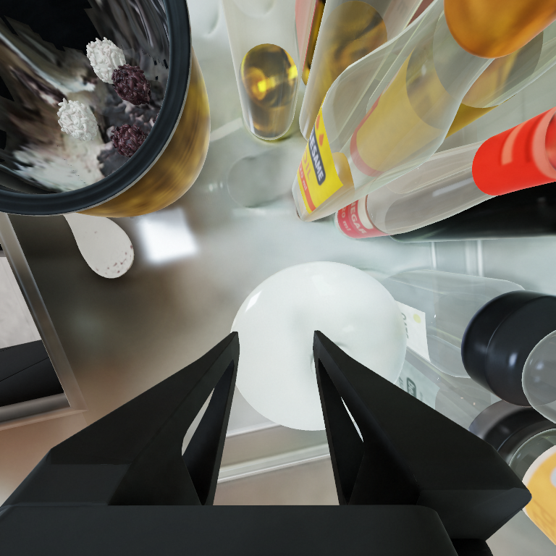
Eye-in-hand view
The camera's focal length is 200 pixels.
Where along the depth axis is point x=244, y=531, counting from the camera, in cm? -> approx. 2.9 cm
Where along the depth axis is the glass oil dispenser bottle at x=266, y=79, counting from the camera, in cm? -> approx. 16.9 cm
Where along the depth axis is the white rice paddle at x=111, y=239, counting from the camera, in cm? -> approx. 27.0 cm
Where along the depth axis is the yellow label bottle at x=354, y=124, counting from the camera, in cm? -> approx. 9.6 cm
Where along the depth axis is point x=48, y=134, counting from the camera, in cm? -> approx. 23.4 cm
